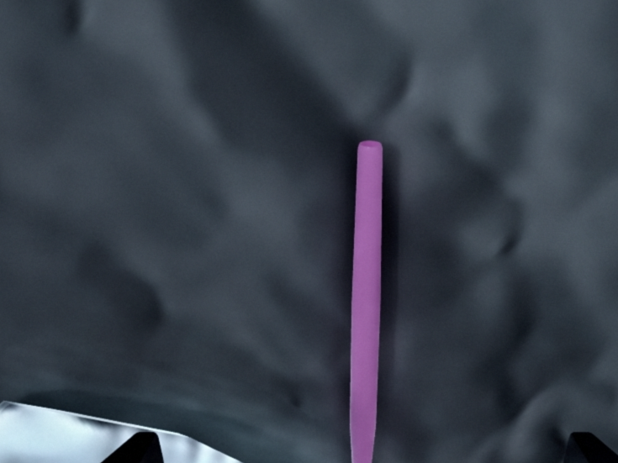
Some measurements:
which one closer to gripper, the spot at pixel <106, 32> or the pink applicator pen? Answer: the pink applicator pen
